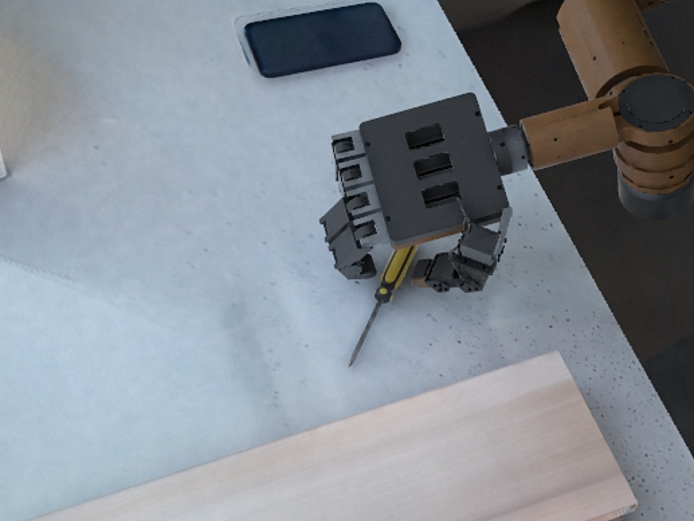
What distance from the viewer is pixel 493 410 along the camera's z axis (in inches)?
49.66

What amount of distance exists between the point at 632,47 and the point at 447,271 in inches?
11.71

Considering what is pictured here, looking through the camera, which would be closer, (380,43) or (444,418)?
(444,418)

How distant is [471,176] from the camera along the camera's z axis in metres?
1.283

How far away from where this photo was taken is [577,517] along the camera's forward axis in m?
1.206

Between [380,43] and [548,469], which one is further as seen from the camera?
[380,43]

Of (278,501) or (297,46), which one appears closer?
(278,501)

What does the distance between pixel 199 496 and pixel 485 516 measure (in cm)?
25.7

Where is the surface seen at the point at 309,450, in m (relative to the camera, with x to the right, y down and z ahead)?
(-0.035, 0.174, 1.233)

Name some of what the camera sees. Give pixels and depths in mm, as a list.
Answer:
- black phone (325, 42): 1595 mm

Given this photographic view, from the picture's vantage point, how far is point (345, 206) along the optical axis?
1299 millimetres

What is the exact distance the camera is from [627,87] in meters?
1.309

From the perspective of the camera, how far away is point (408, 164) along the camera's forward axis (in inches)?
50.84

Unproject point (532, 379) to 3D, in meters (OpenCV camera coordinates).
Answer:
(0.176, 0.113, 1.281)

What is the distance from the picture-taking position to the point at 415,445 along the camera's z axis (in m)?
1.239

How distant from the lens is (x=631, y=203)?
4.508 ft

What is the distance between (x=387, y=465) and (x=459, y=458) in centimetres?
6.7

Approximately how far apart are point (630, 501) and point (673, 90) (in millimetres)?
392
